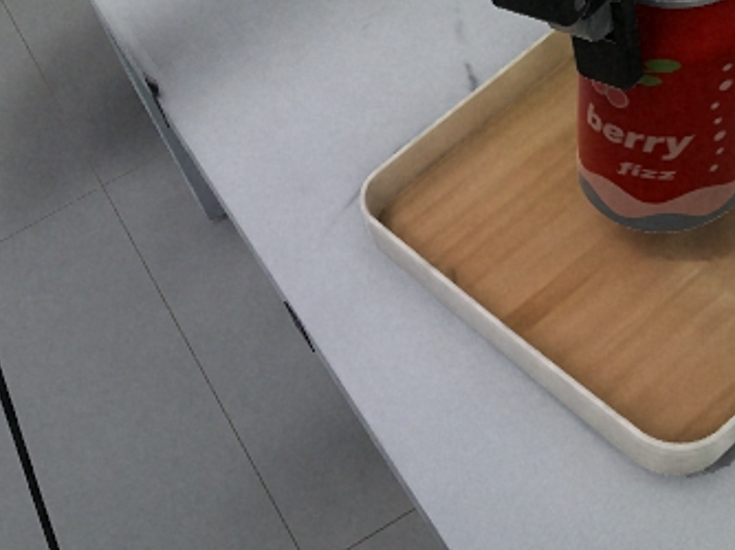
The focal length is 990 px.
Comparing the point at 350,205 with the point at 513,529, the nearer to the camera is the point at 513,529.
Relative to the camera, the point at 513,471 sits at a depth of 378 millimetres.
From the viewpoint of this photo, the point at 401,166 is 453 millimetres away.
The point at 89,234 and the point at 401,166 sit about 856 millimetres from each other.
The distance from the point at 604,348 to the point at 513,471 is 61 millimetres.
Seen from the camera, the point at 139,335 lies at a depth of 1122 millimetres.
